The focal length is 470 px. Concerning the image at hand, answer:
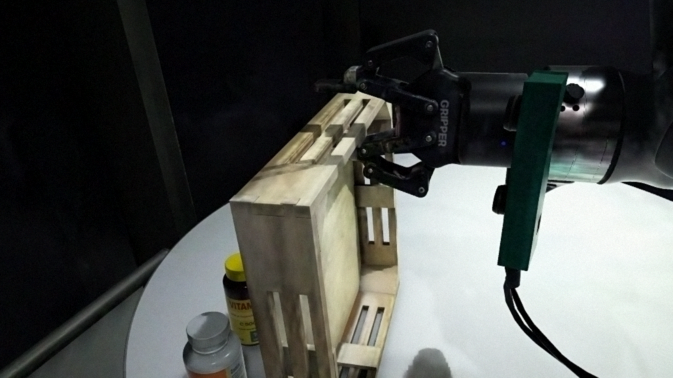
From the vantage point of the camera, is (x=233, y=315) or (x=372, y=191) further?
(x=372, y=191)

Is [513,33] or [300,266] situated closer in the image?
[300,266]

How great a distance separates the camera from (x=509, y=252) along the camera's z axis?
1.067 ft

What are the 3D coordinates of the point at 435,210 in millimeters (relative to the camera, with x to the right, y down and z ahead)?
(180, 39, 857)

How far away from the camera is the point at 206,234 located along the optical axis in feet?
2.672

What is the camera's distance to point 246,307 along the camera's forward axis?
1.781 feet

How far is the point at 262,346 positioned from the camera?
349 mm

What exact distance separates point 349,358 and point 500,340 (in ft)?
0.608

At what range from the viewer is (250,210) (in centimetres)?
29.7

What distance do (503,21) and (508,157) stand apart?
3.830 feet

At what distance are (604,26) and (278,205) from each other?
1.318m

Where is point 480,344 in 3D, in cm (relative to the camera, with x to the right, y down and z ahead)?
(17.2, 18.5, 56.1)

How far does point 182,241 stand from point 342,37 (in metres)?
0.998

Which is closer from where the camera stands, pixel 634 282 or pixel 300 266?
pixel 300 266

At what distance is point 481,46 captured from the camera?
1.430m

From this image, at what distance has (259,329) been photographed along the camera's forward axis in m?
0.341

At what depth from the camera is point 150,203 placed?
100.0 centimetres
